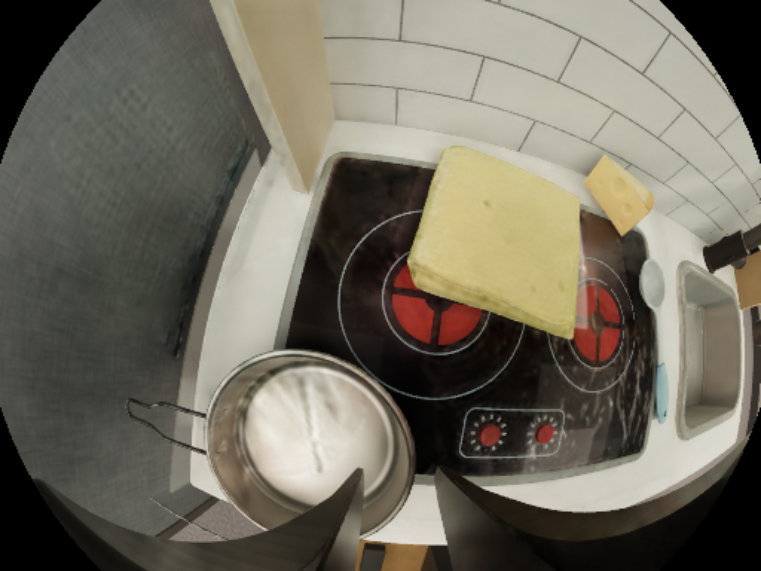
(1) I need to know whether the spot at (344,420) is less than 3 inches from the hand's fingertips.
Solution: yes
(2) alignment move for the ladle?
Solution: 8.4 inches to the right, 2.7 inches up
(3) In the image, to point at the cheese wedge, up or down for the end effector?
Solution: up
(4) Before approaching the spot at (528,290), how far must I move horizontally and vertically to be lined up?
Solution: 2.9 inches to the right, 2.4 inches up
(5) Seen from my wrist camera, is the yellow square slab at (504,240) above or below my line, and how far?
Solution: 3.4 inches up
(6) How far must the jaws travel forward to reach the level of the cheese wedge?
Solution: approximately 3.3 inches
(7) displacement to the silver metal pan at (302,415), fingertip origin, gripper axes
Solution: 1.9 inches to the left, 0.2 inches up, 1.2 inches forward
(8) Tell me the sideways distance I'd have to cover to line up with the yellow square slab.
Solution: 2.5 inches to the right
